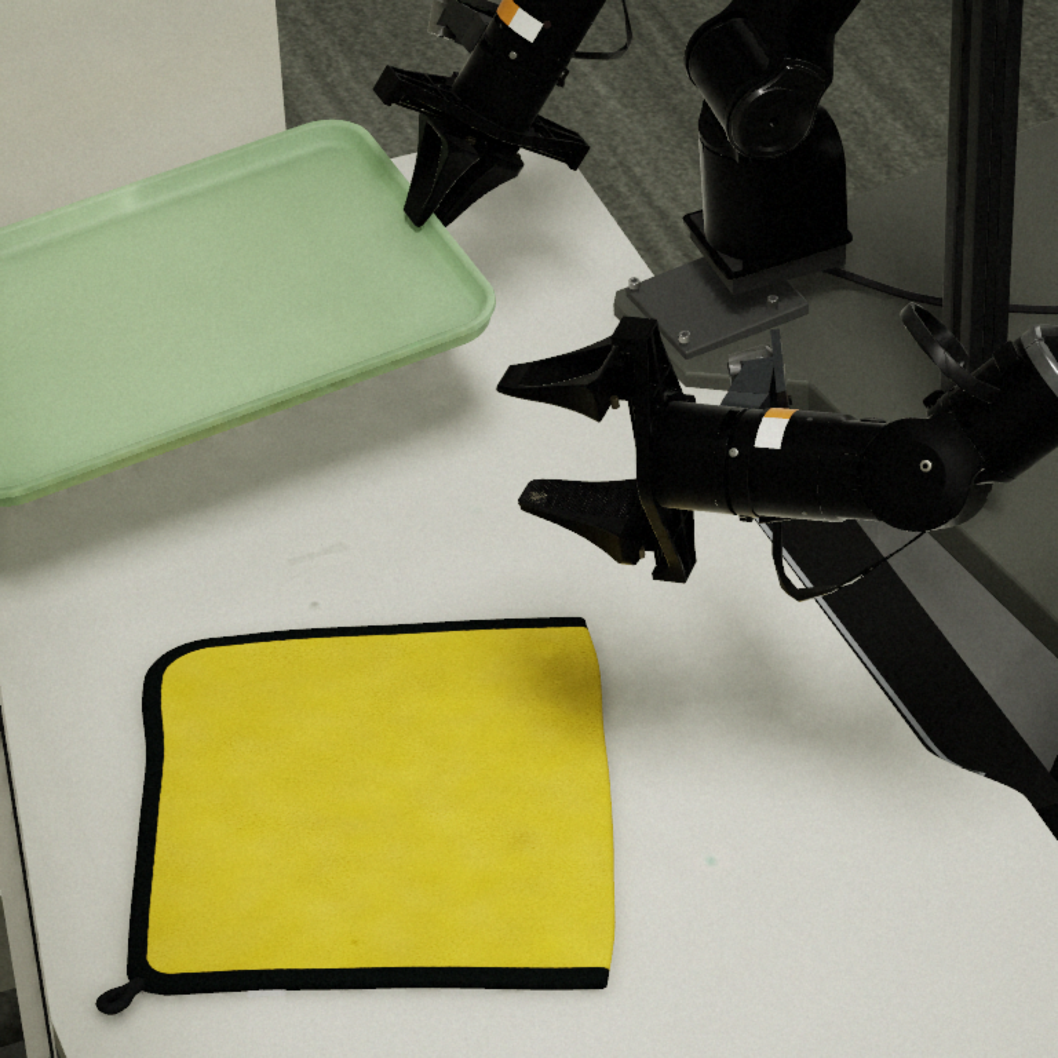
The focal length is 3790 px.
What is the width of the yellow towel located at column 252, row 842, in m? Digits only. 0.28
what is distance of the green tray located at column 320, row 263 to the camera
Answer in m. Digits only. 2.47
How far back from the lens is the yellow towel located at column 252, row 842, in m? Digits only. 2.26
